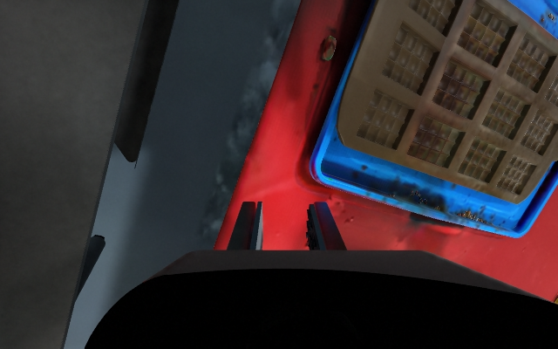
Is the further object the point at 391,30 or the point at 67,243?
the point at 67,243

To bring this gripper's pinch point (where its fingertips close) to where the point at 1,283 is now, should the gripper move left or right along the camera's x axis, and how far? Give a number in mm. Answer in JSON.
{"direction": "left", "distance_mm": 167}

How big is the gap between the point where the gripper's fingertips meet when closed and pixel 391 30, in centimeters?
11.0

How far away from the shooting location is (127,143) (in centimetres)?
29.2

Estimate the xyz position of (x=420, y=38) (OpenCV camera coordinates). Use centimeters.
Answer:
(7.8, -7.5, 14.6)

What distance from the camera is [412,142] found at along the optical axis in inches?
6.71

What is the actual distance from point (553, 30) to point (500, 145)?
8.5cm

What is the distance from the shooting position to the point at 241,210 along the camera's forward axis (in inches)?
4.40

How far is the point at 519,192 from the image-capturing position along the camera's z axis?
8.53 inches

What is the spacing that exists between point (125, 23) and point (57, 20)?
30mm

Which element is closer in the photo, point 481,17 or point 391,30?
point 391,30

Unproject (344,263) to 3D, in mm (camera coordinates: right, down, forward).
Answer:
(4, 6, 18)

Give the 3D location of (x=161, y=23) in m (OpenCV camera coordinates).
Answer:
(-0.119, -0.153, 0.268)

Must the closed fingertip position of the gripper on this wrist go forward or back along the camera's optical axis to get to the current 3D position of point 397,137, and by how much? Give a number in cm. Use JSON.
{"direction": "forward", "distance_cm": 4.3}

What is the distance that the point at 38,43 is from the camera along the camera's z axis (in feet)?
0.424

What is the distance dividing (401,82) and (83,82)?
174 mm

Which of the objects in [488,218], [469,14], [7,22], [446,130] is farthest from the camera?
[488,218]

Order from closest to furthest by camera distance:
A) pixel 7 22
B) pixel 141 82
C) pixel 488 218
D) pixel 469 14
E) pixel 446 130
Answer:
pixel 7 22 < pixel 469 14 < pixel 446 130 < pixel 488 218 < pixel 141 82

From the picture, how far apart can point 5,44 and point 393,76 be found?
0.196 meters

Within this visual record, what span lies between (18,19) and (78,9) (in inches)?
1.03

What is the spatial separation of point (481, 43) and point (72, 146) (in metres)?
0.247

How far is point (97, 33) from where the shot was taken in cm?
13.5

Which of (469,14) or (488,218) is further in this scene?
(488,218)

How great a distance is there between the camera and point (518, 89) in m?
0.176

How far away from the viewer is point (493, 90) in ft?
0.559

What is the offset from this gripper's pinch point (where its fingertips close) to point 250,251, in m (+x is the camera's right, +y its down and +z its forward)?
(-0.005, -0.015, -0.101)

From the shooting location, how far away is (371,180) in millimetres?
174
